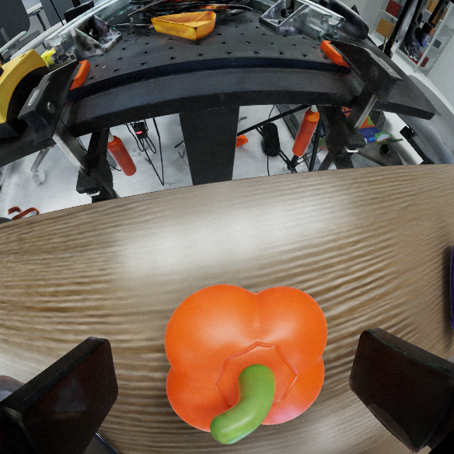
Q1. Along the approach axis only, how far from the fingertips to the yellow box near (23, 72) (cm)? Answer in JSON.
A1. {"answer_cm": 4.4}

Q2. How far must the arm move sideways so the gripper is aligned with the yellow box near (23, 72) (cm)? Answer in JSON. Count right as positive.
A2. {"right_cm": -19.0}

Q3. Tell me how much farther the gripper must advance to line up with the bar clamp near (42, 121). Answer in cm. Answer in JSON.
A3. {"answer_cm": 3.6}

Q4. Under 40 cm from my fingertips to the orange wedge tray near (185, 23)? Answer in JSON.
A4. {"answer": true}

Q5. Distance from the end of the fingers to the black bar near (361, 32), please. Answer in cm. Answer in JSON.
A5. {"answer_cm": 43.4}

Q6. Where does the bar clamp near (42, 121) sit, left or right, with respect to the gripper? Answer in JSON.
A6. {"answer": "left"}

